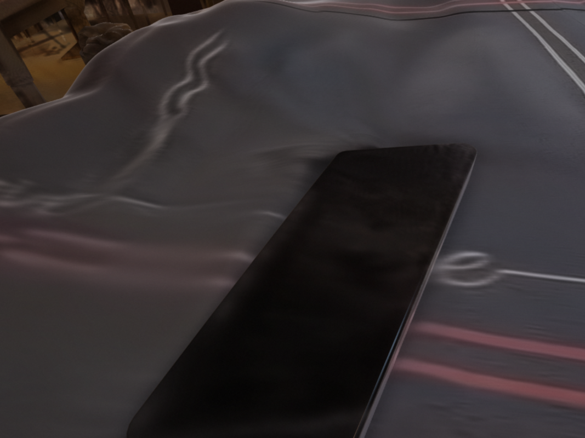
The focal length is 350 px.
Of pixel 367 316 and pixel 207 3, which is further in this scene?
pixel 207 3

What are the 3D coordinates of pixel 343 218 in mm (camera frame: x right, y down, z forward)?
(20, 0, 139)

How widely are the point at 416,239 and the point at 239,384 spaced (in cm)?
7.8

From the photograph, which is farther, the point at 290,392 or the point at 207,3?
the point at 207,3

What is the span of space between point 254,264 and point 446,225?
7.4 centimetres

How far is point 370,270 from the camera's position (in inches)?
4.75

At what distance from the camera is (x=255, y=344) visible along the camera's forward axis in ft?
0.351

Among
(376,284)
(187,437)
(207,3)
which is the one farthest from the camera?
(207,3)

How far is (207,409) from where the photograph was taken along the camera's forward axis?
0.316ft

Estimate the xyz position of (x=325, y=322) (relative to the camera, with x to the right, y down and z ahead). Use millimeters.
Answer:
(11, 32, 109)

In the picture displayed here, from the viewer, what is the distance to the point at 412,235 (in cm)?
12.9

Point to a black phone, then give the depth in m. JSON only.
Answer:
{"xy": [244, 375], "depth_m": 0.101}

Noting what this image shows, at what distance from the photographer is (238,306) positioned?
117mm

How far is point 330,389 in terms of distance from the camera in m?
0.095

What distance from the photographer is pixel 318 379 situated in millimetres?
98

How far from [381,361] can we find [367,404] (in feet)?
0.041

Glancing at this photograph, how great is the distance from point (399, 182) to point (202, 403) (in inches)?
4.37

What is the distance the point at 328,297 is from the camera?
0.115 m
